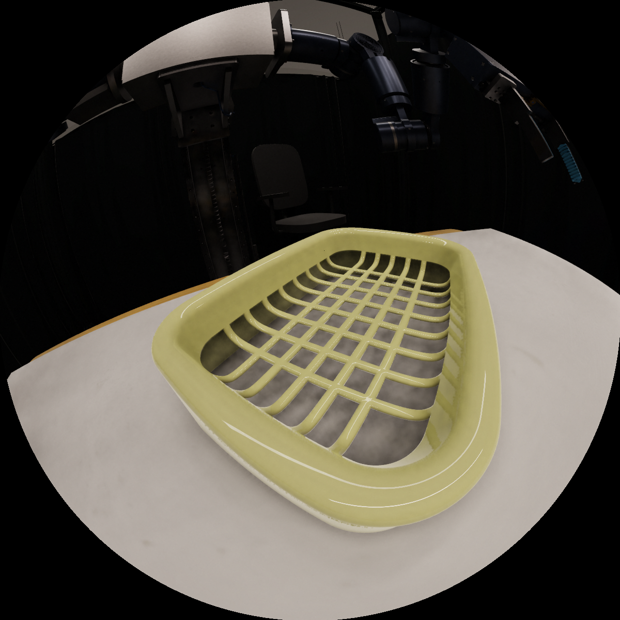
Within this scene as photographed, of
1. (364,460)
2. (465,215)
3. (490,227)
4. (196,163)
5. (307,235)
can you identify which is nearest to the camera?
(364,460)

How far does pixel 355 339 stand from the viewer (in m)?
0.064

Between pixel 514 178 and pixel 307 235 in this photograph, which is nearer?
pixel 514 178

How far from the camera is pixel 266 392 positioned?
70 millimetres

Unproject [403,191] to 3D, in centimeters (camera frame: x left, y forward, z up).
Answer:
(-58.5, 110.8, 74.2)

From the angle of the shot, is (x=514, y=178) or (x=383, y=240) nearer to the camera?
(x=383, y=240)

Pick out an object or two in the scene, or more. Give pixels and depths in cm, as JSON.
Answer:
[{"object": "light green soap dish", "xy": [301, 465], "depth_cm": 2.1}]

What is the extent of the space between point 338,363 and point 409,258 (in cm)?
6.9

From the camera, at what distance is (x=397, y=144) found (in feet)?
1.075

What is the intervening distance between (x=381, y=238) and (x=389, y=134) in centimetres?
39.6

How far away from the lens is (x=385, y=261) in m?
0.123

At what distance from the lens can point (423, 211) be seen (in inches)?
55.18

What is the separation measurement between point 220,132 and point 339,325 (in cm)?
60.6

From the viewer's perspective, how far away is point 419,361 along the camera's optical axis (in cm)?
7.3

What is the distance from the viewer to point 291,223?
135.5 cm

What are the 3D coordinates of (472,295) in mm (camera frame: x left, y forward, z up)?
(-46, 48, 4)

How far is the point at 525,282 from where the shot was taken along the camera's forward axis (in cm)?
11.1

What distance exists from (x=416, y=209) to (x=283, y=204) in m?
1.060
